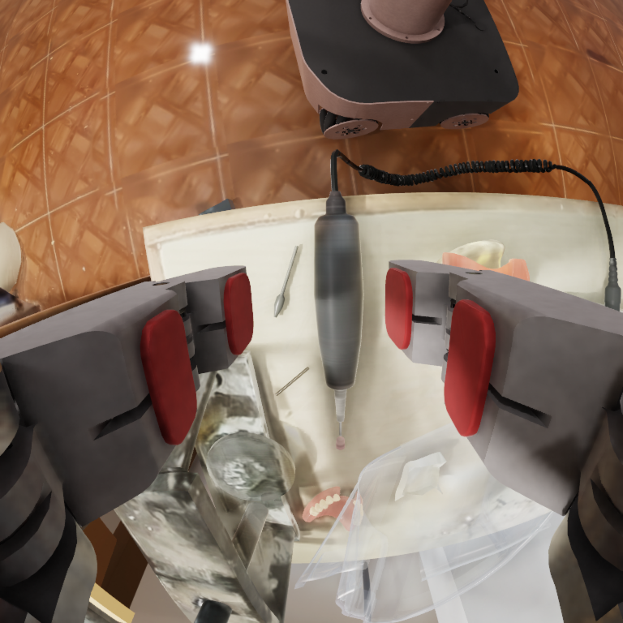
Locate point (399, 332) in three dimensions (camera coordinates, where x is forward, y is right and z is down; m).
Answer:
(0.119, 0.034, 0.008)

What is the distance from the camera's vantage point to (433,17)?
39.0cm

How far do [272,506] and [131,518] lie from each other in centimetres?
15.8

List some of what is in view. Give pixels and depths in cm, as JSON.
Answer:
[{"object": "black coiled cord", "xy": [534, 164], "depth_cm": 21.8}, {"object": "grey rotary handpiece", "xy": [342, 239], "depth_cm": 17.1}, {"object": "black plug", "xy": [612, 287], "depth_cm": 17.5}, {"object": "pink denture", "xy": [326, 506], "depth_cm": 23.4}]

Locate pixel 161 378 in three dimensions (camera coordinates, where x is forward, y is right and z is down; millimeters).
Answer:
(60, -32, 14)

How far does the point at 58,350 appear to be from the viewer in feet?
0.129

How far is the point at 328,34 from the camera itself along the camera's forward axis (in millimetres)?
476

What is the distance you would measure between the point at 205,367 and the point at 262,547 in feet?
0.751

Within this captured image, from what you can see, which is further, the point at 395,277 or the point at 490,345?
the point at 395,277

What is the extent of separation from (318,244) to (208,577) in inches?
7.74

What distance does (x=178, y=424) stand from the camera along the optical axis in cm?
6.6

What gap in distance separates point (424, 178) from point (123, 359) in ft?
1.149

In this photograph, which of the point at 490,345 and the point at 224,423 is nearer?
the point at 490,345

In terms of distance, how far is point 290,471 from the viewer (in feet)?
0.725

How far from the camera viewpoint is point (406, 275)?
0.112 meters

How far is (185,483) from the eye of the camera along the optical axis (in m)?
0.108

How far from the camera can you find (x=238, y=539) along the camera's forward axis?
17.5 centimetres

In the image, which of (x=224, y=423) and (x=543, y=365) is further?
(x=224, y=423)
